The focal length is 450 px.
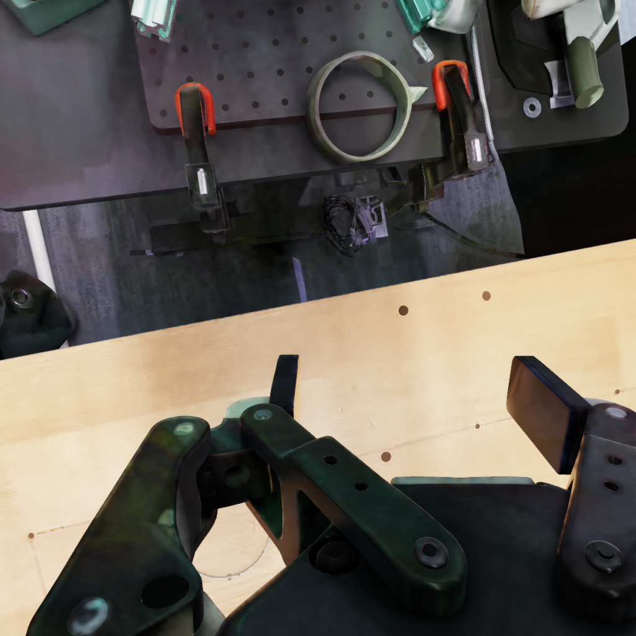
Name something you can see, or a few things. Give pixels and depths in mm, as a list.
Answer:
- ring (360, 58): 370 mm

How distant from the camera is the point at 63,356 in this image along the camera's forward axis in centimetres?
36.2

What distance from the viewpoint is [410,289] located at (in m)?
0.403

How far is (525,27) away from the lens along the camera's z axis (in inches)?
16.94

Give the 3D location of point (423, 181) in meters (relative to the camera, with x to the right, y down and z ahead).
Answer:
(0.109, -0.141, 0.465)

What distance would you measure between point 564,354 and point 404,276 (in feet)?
2.894

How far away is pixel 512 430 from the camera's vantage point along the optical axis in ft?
1.382

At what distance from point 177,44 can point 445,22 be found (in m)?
0.221

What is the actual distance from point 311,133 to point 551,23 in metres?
0.266

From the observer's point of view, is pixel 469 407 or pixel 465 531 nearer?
pixel 465 531

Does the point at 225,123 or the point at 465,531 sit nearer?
the point at 465,531

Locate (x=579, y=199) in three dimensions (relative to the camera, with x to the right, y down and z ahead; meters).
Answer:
(0.630, -0.286, 1.082)

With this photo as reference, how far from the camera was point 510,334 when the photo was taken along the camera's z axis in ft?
1.374

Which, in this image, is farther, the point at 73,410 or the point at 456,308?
the point at 456,308

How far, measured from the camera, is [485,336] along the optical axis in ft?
1.362

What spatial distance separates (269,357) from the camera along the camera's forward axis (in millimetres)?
386

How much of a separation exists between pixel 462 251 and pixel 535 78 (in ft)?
3.014

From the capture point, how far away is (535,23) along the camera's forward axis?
1.416ft
